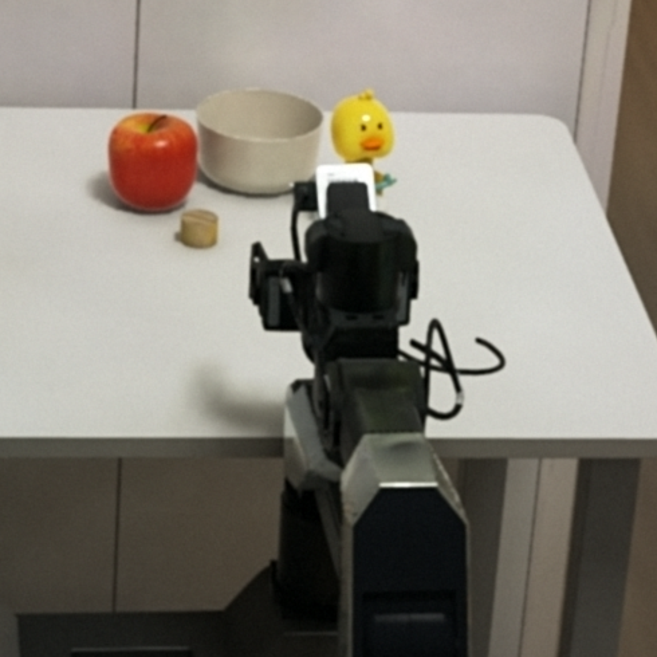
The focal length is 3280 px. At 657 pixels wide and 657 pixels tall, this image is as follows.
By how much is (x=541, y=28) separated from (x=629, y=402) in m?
0.553

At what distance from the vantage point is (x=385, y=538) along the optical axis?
2.057 m

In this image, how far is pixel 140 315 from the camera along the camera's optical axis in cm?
257.8

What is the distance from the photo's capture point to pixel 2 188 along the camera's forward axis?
109.11 inches

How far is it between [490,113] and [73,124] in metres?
0.382

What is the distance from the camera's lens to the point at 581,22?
9.665 ft

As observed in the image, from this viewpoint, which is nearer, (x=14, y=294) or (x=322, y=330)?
(x=322, y=330)

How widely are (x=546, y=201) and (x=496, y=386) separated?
0.348 meters

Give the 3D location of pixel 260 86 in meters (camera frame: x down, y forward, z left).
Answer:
(-0.217, 2.942, 0.061)

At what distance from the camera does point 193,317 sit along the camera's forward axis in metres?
2.581

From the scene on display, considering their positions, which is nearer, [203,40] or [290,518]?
[290,518]

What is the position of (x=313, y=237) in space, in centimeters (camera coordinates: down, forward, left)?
(-6.2, 223.4, 1.1)

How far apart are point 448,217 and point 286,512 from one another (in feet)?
1.579

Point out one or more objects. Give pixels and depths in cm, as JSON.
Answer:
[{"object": "small wooden disc", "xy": [199, 224], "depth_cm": 268.2}, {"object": "yellow duck toy", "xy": [365, 142], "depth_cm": 267.8}, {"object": "bowl", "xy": [279, 133], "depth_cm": 286.0}, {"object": "red apple", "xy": [150, 181], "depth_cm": 271.9}]

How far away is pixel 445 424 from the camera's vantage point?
2451mm

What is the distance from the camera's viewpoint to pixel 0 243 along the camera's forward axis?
105.40 inches

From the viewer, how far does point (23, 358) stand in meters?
2.502

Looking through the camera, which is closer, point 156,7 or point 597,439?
point 597,439
